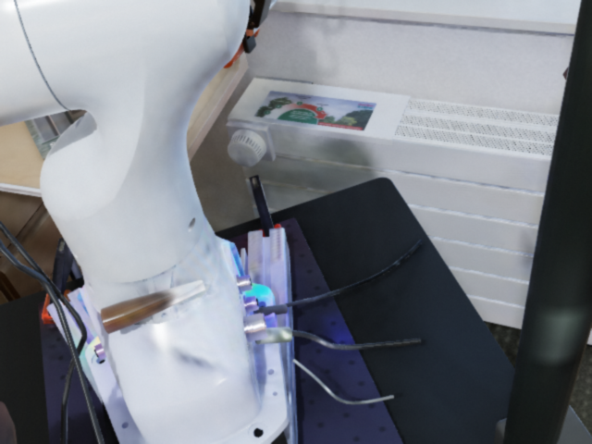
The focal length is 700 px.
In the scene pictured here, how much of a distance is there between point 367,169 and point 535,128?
28.1 centimetres

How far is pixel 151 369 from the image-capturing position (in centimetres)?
55.0

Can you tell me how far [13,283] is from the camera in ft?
4.105

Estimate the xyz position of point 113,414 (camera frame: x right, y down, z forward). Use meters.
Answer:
(-0.160, 0.169, 0.610)

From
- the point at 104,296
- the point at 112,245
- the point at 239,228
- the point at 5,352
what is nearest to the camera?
the point at 112,245

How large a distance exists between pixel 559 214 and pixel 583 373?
1.228 meters

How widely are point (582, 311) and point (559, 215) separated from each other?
9.1 centimetres

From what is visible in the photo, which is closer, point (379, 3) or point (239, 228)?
point (239, 228)

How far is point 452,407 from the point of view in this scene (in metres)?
0.660

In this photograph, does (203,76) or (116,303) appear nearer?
(203,76)

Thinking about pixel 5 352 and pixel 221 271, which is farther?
pixel 5 352

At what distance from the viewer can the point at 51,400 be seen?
2.306 ft

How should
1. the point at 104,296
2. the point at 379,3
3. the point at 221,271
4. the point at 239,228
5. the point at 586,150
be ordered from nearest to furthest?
the point at 586,150 → the point at 104,296 → the point at 221,271 → the point at 239,228 → the point at 379,3

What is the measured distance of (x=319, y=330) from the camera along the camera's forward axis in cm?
71.8

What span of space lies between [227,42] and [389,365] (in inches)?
15.80

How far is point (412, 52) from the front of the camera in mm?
1155

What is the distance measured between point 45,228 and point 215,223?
50.0cm

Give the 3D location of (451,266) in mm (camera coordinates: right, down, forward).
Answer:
(295, 85, 1318)

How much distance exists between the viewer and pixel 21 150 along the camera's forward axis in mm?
1111

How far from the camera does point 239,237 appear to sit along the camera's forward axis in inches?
32.44

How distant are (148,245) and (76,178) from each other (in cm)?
7.2

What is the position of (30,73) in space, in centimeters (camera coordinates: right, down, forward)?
(-15.2, -8.5, 39.9)

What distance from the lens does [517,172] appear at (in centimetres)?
109.3
